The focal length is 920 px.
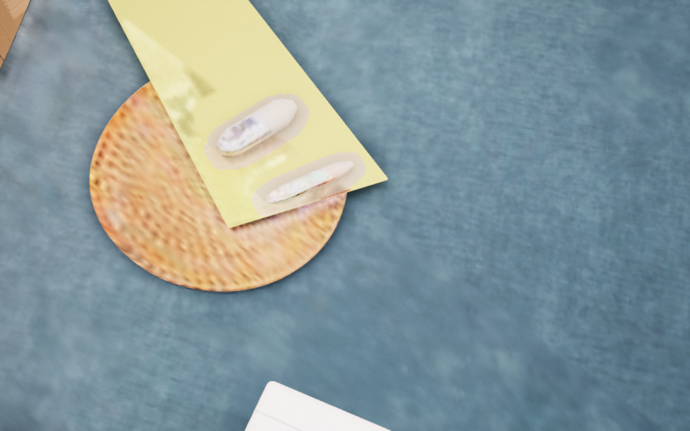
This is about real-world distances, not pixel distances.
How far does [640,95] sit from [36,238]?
40.2 centimetres

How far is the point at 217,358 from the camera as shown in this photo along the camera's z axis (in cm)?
53.0

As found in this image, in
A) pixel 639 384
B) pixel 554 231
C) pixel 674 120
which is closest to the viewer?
pixel 639 384

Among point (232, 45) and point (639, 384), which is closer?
point (639, 384)

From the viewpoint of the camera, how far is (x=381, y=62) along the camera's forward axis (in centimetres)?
61.6

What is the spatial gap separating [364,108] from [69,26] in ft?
0.670

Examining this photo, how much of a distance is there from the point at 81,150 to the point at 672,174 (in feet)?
1.243

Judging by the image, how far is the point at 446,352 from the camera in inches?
21.29

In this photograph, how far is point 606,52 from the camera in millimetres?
632

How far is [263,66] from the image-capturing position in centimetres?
59.6

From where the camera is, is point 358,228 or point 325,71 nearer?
point 358,228

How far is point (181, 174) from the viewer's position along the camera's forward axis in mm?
566

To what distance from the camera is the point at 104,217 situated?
55.2 cm

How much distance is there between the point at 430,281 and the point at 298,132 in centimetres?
12.5

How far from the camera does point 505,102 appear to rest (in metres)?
0.610

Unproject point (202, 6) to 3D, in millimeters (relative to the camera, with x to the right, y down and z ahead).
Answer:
(-95, -139, 611)

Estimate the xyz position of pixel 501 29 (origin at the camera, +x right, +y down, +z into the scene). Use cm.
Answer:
(10.8, -12.8, 63.3)
